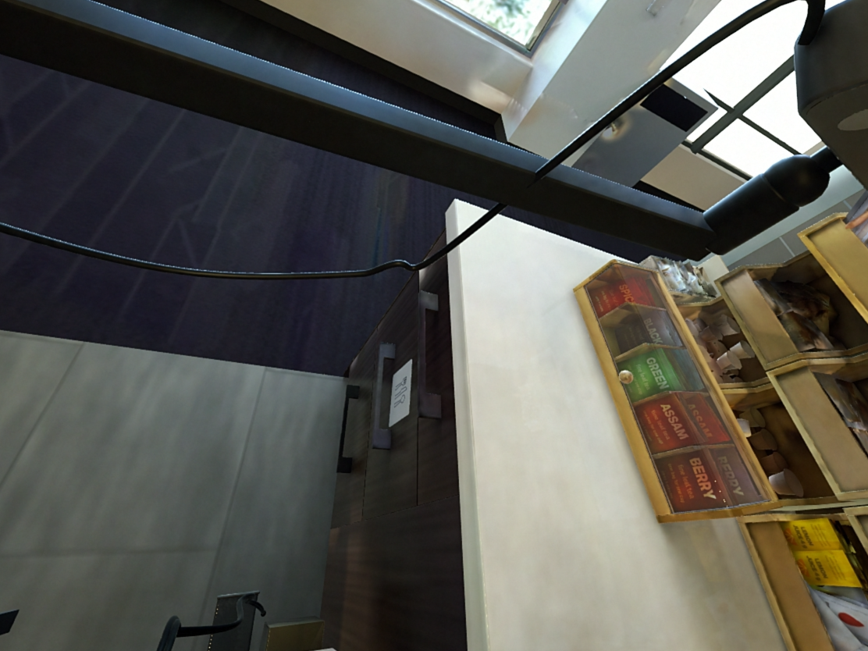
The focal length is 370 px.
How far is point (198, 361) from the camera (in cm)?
111.7
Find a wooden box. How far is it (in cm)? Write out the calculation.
Pixel: (631, 344)
Endpoints: (621, 423), (713, 375)
Span in the image = √((713 - 621)² + (423 - 375)²) = 104 px
True span ≈ 15.1 cm
Depth = focal length · true span / span in the image = 370 · 15.1 / 104 = 53.7 cm
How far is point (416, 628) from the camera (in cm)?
47.2
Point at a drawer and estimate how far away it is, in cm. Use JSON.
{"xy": [392, 380], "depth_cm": 79.4}
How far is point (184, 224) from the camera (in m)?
1.330
